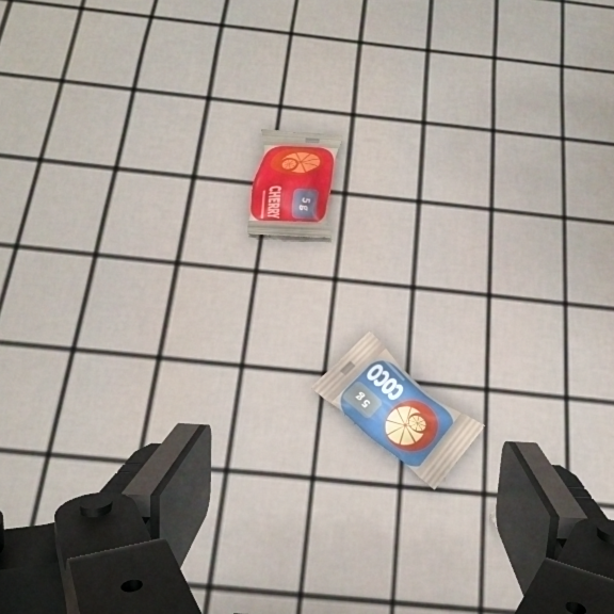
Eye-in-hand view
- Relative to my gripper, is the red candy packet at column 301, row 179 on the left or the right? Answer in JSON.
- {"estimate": "left"}
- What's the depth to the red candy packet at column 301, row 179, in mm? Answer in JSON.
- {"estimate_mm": 323}
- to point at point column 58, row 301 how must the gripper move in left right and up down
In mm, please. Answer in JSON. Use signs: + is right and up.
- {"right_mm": -141, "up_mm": 11}
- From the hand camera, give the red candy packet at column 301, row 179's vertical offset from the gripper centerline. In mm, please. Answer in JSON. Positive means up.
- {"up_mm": 67}
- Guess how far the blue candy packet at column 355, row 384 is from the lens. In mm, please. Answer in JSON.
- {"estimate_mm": 295}
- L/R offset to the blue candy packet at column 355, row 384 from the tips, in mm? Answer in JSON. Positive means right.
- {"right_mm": -2}
